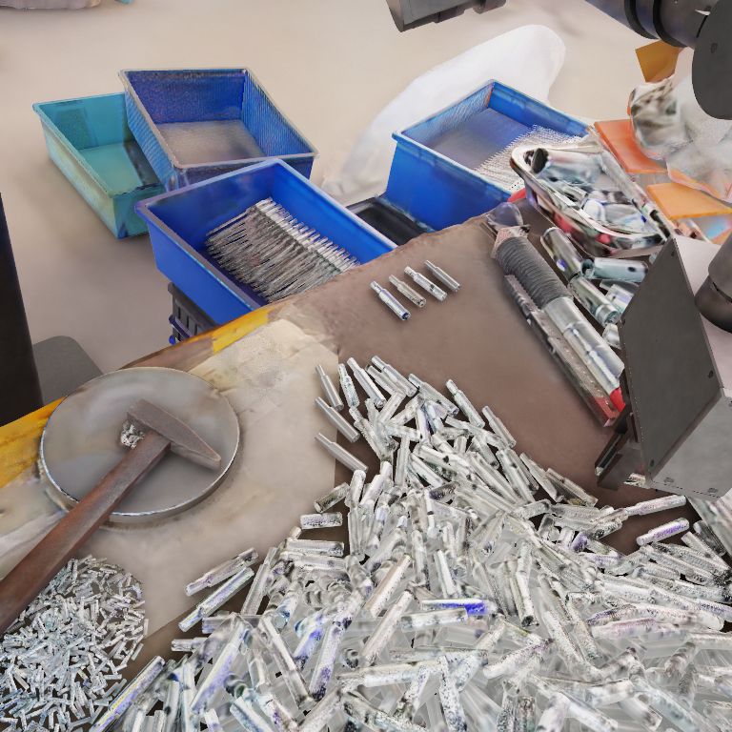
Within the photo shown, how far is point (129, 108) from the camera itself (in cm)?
150.7

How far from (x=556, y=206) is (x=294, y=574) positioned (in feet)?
1.65

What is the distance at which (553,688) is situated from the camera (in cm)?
31.8

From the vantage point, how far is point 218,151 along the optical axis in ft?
5.14

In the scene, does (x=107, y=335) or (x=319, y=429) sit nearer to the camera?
(x=319, y=429)

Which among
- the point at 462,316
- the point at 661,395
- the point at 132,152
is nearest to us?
the point at 661,395

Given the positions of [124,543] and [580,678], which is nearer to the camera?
[580,678]

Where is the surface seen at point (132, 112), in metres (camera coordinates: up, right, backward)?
(0.550, -0.506, -1.486)

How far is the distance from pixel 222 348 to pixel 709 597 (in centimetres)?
39.6

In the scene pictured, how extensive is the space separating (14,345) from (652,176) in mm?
714

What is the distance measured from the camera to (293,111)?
6.720 feet

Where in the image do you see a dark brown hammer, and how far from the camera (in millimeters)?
(85, 524), 400 millimeters

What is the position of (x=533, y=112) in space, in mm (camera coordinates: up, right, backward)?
(526, 348, -1422)

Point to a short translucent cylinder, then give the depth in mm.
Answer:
[518,592], 369 mm

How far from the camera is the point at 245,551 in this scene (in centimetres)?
42.4

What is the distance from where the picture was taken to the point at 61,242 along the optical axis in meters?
1.44

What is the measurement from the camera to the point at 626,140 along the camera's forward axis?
29.70 inches

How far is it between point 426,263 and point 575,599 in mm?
377

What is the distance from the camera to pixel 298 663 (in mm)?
338
